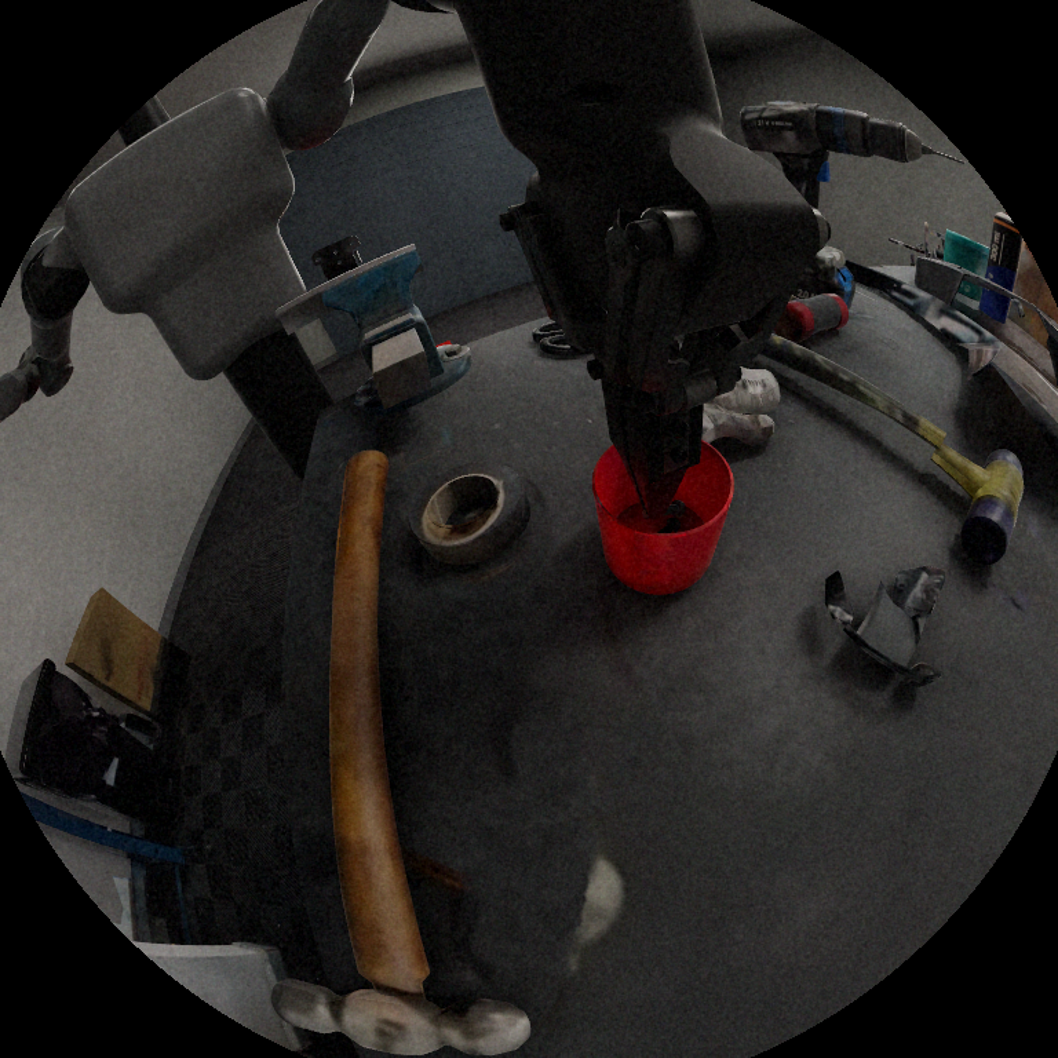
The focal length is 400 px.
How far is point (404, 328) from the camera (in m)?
0.28
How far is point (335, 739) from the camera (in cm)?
12.8
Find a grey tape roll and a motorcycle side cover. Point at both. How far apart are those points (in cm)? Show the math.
Grey tape roll: pixel (422, 515), depth ≈ 19.6 cm
Motorcycle side cover: pixel (886, 285), depth ≈ 30.7 cm
Offset across the image ≈ 63.7 cm
Depth offset = 30.7 − 19.6 = 11.1 cm
Distance = √(offset across the image² + depth offset²) = √(63.7² + 11.1²) = 64.7 cm
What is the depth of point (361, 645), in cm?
15.7
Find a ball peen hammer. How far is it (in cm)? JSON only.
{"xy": [365, 908], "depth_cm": 8.2}
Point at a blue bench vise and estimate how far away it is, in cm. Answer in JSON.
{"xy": [387, 299], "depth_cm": 29.8}
